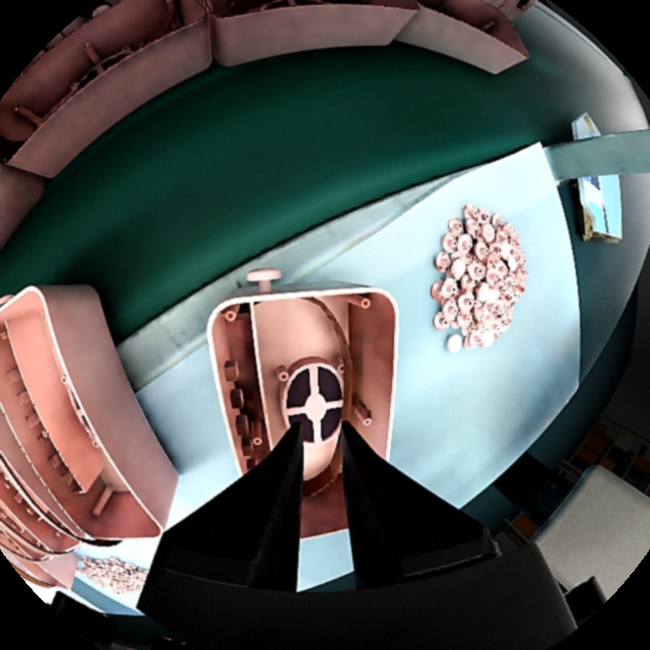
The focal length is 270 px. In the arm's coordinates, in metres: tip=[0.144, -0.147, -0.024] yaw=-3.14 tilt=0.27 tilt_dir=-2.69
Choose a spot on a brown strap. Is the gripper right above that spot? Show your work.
Brown strap: pixel (347, 375)
Going straight down, the gripper lands at: (295, 372)
Error right in the picture ≈ 0.030 m
Error up in the picture ≈ 0.000 m
Picture right, in the arm's axes = (cos(yaw), sin(yaw)) = (cos(-3.14), sin(-3.14)) = (-1.000, -0.002)
Picture up, in the arm's axes = (-sin(yaw), cos(yaw)) = (0.002, -1.000)
Move = error right × picture right + error up × picture up = 0.030 × (-1.000, -0.002) + 0.000 × (0.002, -1.000) = (-0.030, 0.000) m
New position = tip + move = (0.144, -0.147) + (-0.030, 0.000) = (0.114, -0.147) m
Distance to move = √((-0.030)² + 0.000²) = 0.030 m
Lined up (within 0.02 m)? 0.030 ≥ 0.02, so no
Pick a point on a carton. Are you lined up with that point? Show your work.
Carton: pixel (589, 199)
Going straight down, the gripper lands at: (295, 372)
Error right in the picture ≈ 0.383 m
Error up in the picture ≈ 0.175 m
Picture right, in the arm's axes = (cos(yaw), sin(yaw)) = (cos(-3.14), sin(-3.14)) = (-1.000, -0.002)
Picture up, in the arm's axes = (-sin(yaw), cos(yaw)) = (0.002, -1.000)
Move = error right × picture right + error up × picture up = 0.383 × (-1.000, -0.002) + 0.175 × (0.002, -1.000) = (-0.383, -0.176) m
New position = tip + move = (0.144, -0.147) + (-0.383, -0.176) = (-0.239, -0.323) m
Distance to move = √((-0.383)² + (-0.176)²) = 0.422 m
Lined up (within 0.02 m)? 0.422 ≥ 0.02, so no
